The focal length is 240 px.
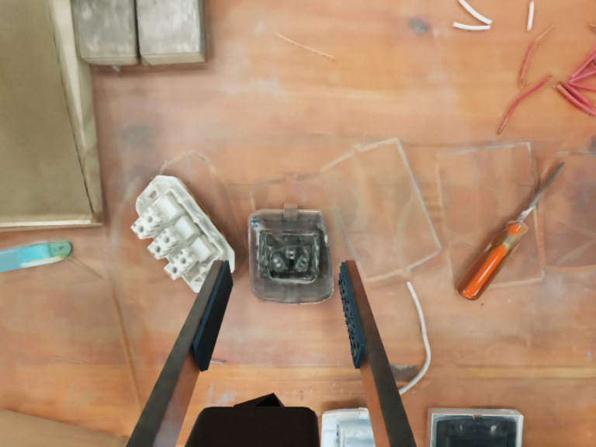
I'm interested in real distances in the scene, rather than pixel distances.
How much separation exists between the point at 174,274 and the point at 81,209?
0.088 meters

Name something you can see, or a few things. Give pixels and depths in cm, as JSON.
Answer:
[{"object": "smoky clear socket", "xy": [306, 264], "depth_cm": 19.0}, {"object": "off-white electrical module", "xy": [168, 206], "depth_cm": 19.2}, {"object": "orange screwdriver", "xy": [471, 285], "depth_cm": 20.6}, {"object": "flat blue bar", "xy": [31, 259], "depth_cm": 21.5}]

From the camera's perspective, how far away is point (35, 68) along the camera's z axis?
0.174 m

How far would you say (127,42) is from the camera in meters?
0.195

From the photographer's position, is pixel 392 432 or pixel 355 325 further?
pixel 355 325

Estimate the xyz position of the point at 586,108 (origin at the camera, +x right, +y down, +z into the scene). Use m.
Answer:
(0.252, -0.101, 0.213)

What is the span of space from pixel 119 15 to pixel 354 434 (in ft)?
1.290

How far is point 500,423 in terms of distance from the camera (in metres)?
0.221

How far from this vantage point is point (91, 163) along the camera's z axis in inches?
8.14

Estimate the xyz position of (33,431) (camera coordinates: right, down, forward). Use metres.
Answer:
(-0.228, 0.179, 0.211)

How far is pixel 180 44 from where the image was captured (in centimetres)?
19.6

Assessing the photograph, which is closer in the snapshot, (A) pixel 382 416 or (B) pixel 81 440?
(A) pixel 382 416

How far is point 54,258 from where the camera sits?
21.6cm

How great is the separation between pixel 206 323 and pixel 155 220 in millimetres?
112

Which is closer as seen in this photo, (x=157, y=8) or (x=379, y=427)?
(x=379, y=427)

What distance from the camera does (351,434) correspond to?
206mm

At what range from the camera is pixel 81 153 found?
20.1cm

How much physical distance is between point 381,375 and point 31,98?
26.7cm
